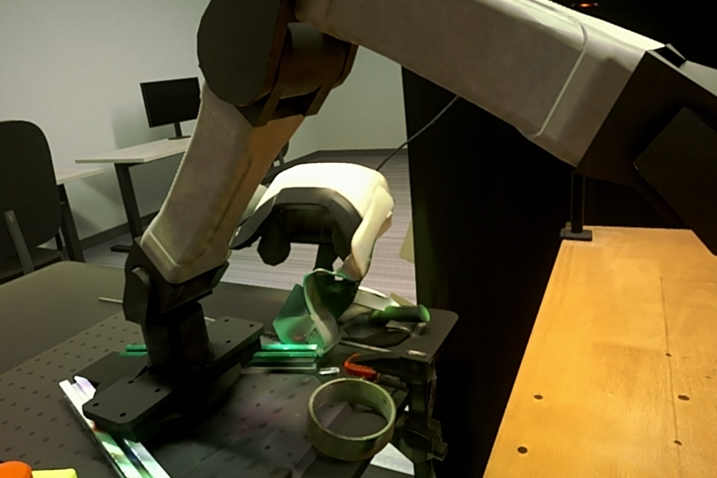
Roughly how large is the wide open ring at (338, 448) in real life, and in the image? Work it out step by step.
Actual size ≈ 8.3 cm
Opposite edges: (307, 411), (393, 427)
Apparent size = √((393 - 307)² + (427 - 411)²) = 87 px
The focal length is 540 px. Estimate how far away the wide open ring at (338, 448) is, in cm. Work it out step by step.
Depth = focal length · actual size / apparent size = 540 · 8.3 / 87 = 51.5 cm
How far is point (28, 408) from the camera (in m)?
0.614
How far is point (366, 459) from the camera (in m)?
0.503
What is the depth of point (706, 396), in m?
0.508
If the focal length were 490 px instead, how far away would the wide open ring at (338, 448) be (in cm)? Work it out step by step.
Depth = focal length · actual size / apparent size = 490 · 8.3 / 87 = 46.7 cm
